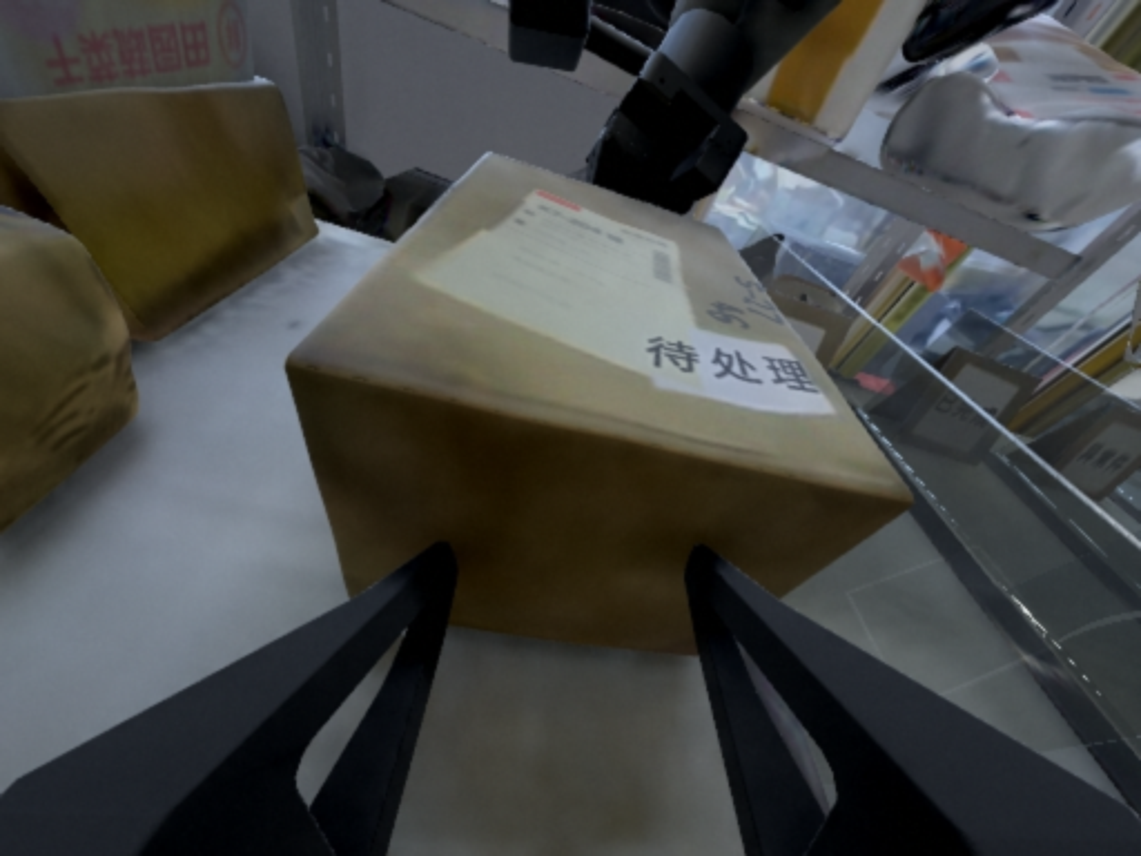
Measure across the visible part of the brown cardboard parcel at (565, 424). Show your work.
True size ≈ 19.2 cm
Edge pixels: (343, 582), (762, 286)
Size in pixels = sqrt((762 - 343)^2 + (582 - 286)^2) = 513 px
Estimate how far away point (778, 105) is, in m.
0.330
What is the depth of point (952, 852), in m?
0.036
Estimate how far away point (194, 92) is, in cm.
21.5
